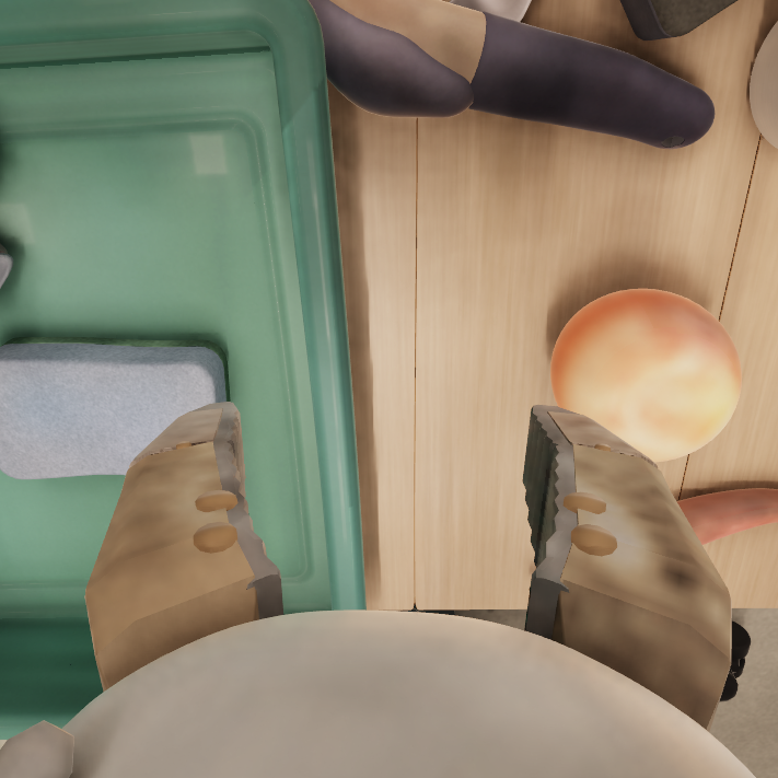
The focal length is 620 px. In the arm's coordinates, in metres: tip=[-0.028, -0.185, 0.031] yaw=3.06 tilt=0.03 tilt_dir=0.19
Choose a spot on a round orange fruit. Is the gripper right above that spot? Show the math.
Round orange fruit: pixel (676, 352)
Spot straight below the gripper: (385, 285)
Error right in the picture: about 0.112 m
Error up in the picture: about -0.005 m
Picture right, in the arm's axes = (cos(yaw), sin(yaw)) = (cos(3.06), sin(3.06)) = (-0.997, 0.082)
Picture up, in the arm's axes = (-sin(yaw), cos(yaw)) = (-0.082, -0.997)
Move = error right * picture right + error up * picture up = 0.112 * (-0.997, 0.082) + (-0.005) * (-0.082, -0.997) = (-0.111, 0.014) m
Goal = tip + move = (-0.028, -0.185) + (-0.111, 0.014) = (-0.139, -0.171) m
Length of the move = sqrt((-0.111)^2 + 0.014^2) = 0.112 m
Lined up (within 0.02 m)? 0.112 >= 0.02, so no
